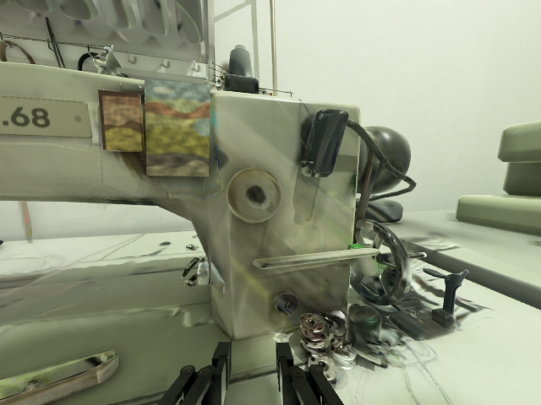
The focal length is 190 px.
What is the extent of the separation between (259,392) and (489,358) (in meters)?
0.192

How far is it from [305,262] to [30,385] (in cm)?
20.5

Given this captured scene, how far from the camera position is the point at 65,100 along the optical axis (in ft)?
0.390

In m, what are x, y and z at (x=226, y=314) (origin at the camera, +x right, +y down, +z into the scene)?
(-0.042, 0.104, 0.173)

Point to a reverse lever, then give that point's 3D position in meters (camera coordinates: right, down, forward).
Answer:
(354, 256), at (0.069, 0.045, 0.162)

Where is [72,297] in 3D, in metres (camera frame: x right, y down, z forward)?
(-0.241, 0.115, 0.213)

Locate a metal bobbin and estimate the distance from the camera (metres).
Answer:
(307, 321), 0.161 metres

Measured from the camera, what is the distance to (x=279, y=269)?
0.175m

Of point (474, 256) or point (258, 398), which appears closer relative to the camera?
point (258, 398)

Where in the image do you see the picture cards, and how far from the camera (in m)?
(168, 157), 0.138 m

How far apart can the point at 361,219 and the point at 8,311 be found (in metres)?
0.404

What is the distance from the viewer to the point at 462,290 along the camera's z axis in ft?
0.871

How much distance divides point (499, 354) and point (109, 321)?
0.357m

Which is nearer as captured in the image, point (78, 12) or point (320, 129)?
point (320, 129)

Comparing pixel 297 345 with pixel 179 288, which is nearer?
pixel 297 345

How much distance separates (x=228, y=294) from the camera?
0.553ft

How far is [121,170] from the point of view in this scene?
137 millimetres

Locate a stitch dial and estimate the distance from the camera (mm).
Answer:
(261,187), 141 mm

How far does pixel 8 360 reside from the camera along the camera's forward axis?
13.7cm

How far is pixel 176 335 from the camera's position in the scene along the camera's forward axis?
6.68 inches

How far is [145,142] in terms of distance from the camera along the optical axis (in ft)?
0.454
